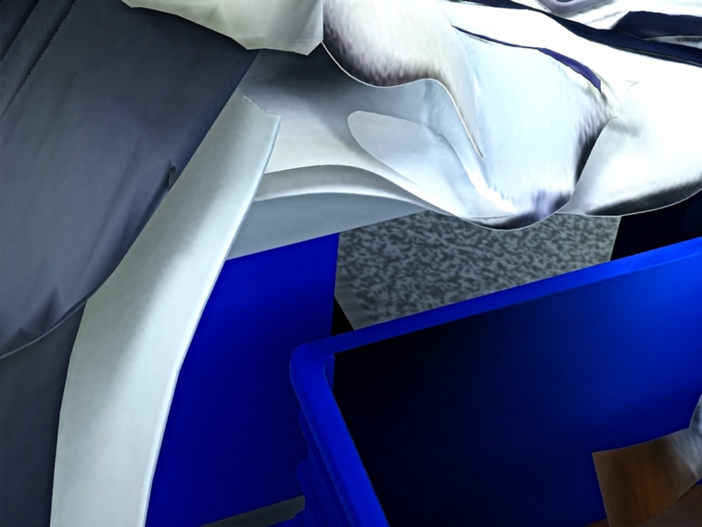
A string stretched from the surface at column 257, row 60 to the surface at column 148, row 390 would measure 0.42 m.
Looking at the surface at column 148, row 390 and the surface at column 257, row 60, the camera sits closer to the surface at column 148, row 390.
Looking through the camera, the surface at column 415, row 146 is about 0.90 m away.
